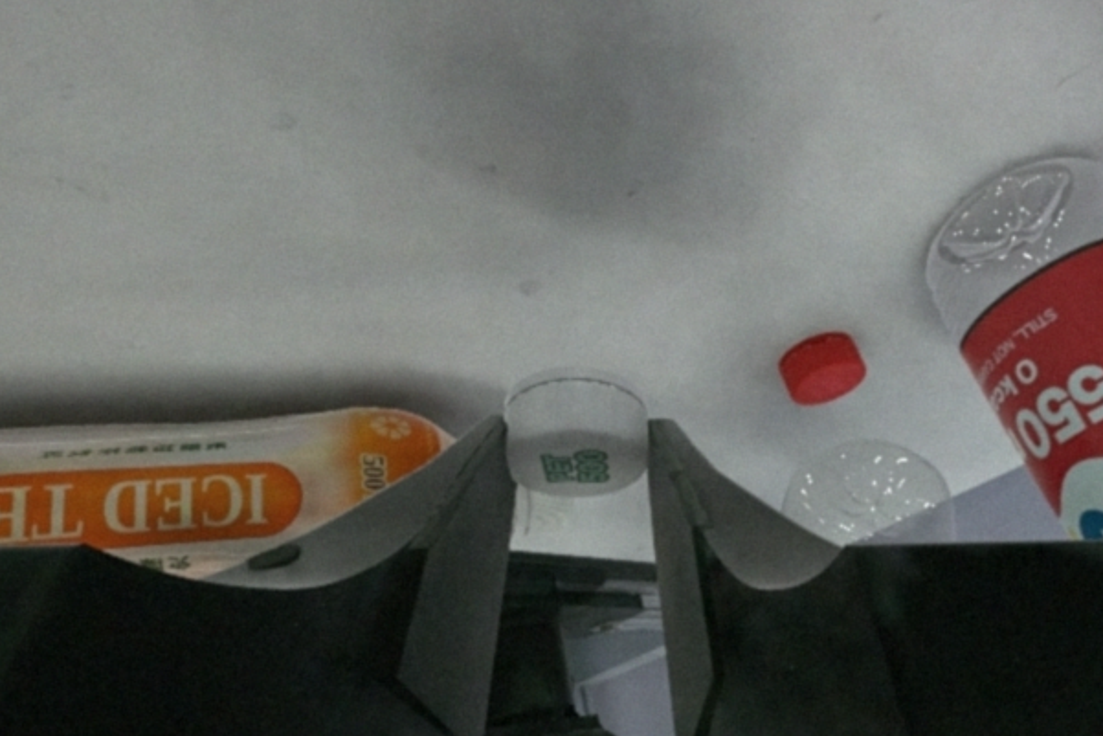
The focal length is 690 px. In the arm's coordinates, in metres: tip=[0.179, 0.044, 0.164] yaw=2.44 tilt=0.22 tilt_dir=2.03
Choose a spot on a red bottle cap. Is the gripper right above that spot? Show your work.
Red bottle cap: pixel (821, 375)
Spot straight below the gripper: (526, 196)
Offset right in the picture ≈ 0.100 m
Offset up in the picture ≈ -0.095 m
Picture right, in the arm's axes = (cos(yaw), sin(yaw)) = (cos(2.44), sin(2.44)) = (-0.764, 0.645)
Picture up, in the arm's axes = (-sin(yaw), cos(yaw)) = (-0.645, -0.764)
Move = offset right × picture right + offset up × picture up = 0.100 × (-0.764, 0.645) + (-0.095) × (-0.645, -0.764) = (-0.015, 0.137) m
New position = tip + move = (0.179, 0.044) + (-0.015, 0.137) = (0.164, 0.181) m
Distance to move = √((-0.015)² + 0.137²) = 0.138 m
Lined up (within 0.02 m)? 0.138 ≥ 0.02, so no
